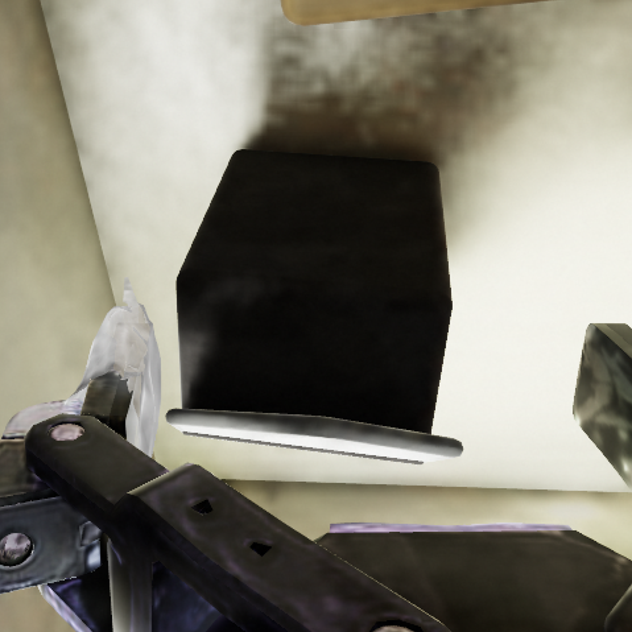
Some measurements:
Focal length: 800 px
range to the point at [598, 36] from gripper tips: 11cm
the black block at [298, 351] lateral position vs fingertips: Left by 1cm
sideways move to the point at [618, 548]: Right by 10cm
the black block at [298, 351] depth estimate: 18cm
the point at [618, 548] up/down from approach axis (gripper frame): Down by 10cm
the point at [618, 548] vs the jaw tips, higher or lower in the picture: Lower
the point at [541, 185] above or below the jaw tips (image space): Above
